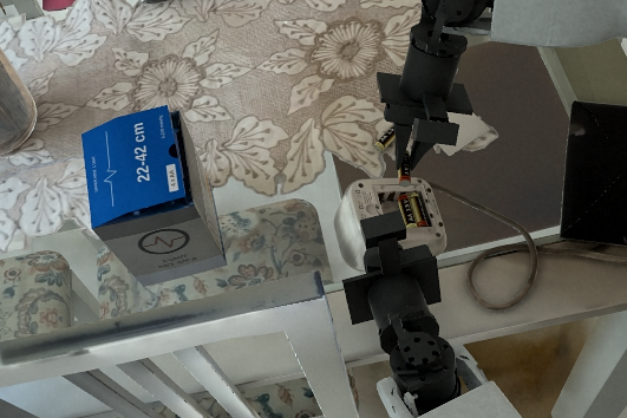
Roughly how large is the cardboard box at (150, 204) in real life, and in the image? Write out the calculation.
Physical span ≈ 22.0 cm
Edges: (128, 114), (169, 280)
Apparent span = √((169 − 128)² + (280 − 114)²) = 171 px
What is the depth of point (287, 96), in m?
1.134
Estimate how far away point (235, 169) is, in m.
1.085
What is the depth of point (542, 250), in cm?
96.4
